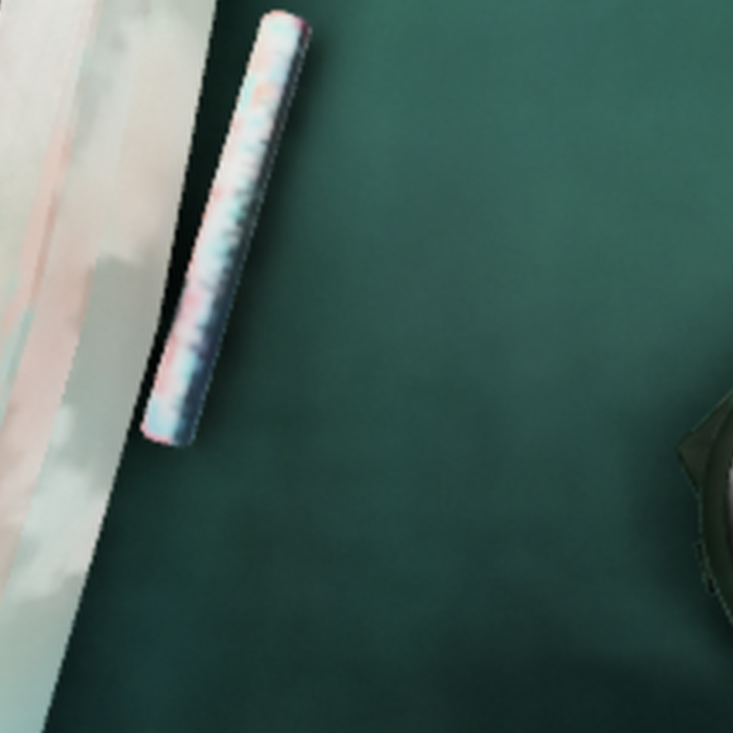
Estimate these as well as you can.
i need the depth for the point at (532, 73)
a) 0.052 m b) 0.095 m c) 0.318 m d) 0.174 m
d
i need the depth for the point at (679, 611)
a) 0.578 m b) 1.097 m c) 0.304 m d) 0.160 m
d
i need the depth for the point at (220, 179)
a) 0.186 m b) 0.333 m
a
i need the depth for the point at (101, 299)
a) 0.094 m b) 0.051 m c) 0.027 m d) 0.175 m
d
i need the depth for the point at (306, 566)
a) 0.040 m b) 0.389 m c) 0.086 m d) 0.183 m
d
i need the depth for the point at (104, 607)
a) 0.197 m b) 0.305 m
a
